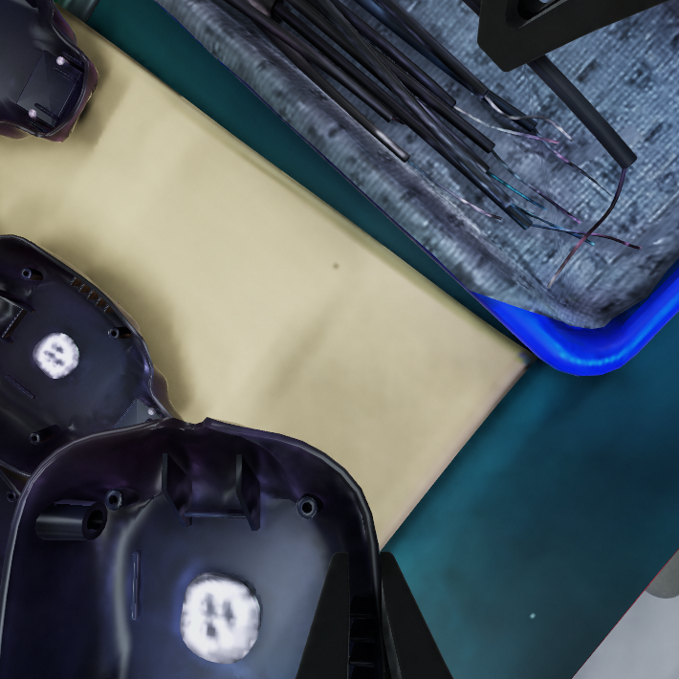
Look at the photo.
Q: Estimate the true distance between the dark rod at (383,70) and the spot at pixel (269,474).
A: 0.178 m
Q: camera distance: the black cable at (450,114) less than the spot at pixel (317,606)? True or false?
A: false
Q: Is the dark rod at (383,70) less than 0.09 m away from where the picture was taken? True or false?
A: false
